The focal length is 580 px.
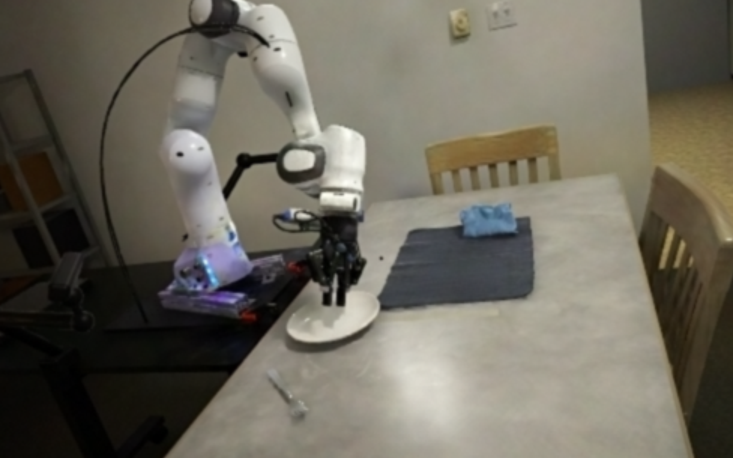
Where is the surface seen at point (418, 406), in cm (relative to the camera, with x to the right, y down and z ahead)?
(8.1, 27.6, 89.9)

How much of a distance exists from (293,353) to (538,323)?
0.470 meters

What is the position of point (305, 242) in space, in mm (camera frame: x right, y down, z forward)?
(-325, 72, 3076)

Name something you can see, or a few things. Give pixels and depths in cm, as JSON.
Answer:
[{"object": "chair", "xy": [497, 144], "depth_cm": 186.1}, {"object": "blue cloth", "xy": [493, 222], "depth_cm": 142.7}, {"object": "dark blue table mat", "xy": [446, 259], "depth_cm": 137.3}, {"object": "fork", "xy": [272, 373], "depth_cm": 107.6}]

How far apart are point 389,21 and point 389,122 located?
44.3 cm

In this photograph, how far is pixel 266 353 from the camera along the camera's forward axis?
3.810 feet

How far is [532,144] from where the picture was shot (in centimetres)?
181.9

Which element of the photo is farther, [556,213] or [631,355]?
[556,213]

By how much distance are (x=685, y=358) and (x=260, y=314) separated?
35.01 inches

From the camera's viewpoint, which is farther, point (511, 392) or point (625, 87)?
point (625, 87)

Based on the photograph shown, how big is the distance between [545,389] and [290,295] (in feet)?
2.485

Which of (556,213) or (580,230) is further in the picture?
(556,213)

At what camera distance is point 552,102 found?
7.987ft

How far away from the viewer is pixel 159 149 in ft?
4.477

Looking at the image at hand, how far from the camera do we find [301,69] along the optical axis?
1217mm

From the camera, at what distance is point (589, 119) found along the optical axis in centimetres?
241.7

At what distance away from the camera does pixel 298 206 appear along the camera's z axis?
9.847ft

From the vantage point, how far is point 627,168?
245.2cm
